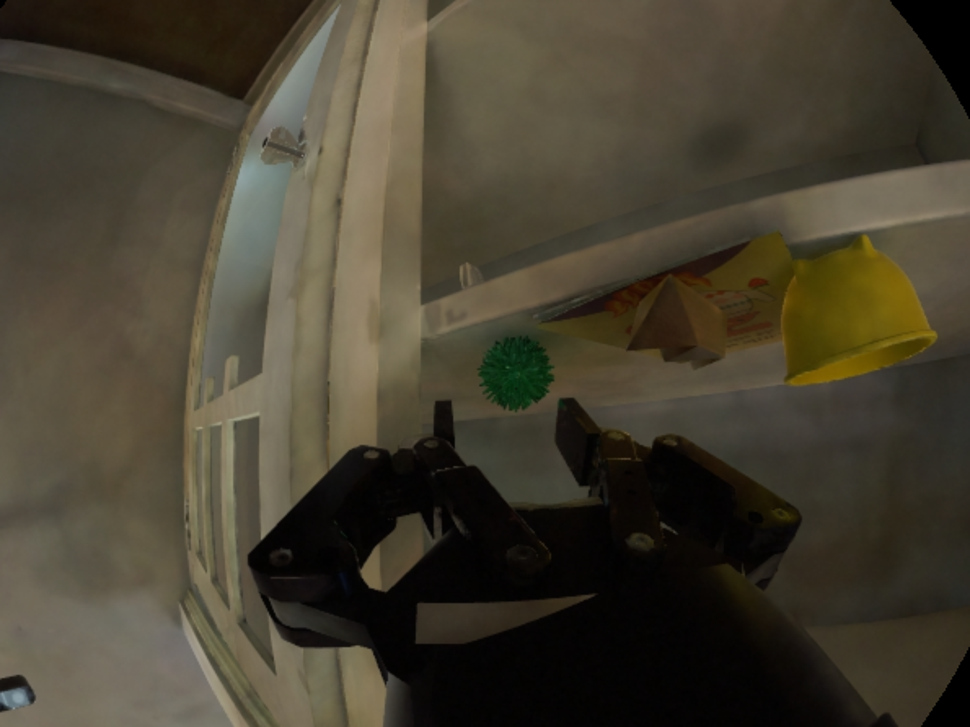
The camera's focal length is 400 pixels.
the move, not forward, that aims the claw at the green spiky ball @ 515,374? Use metres. right: 0.008 m / up: 0.014 m
Determine the left-right offset of the surface at 398,398 from the fingertips. Use metres. left: 0.047 m
State the lateral offset of the cabinet door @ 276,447 with respect to the gripper tips. Use metres. left: 0.119 m
What's the left-right separation from the fingertips to the surface at 206,444? Use metres. left: 0.299 m
